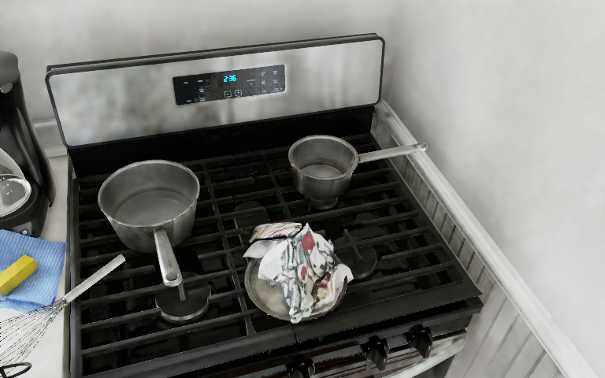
> If you measured straight from the grate at (241, 344) to the silver whisk at (95, 278) with a ruler, what would you get in cm? Answer in a sentence.
The segment joining the grate at (241, 344) and the silver whisk at (95, 278) has a length of 30.0cm.
> If you measured straight from the smaller pot at (311, 161) to the white patterned cloth at (284, 257) with a ruler, what would you get in cm? Answer in a sentence.
The segment joining the smaller pot at (311, 161) and the white patterned cloth at (284, 257) has a length of 37.2cm.
> If you measured straight from the yellow block at (13, 273) to the larger pot at (169, 195) with a ruler, what would you get in cm? Answer in a sentence.
The segment joining the yellow block at (13, 273) and the larger pot at (169, 195) has a length of 32.8cm.
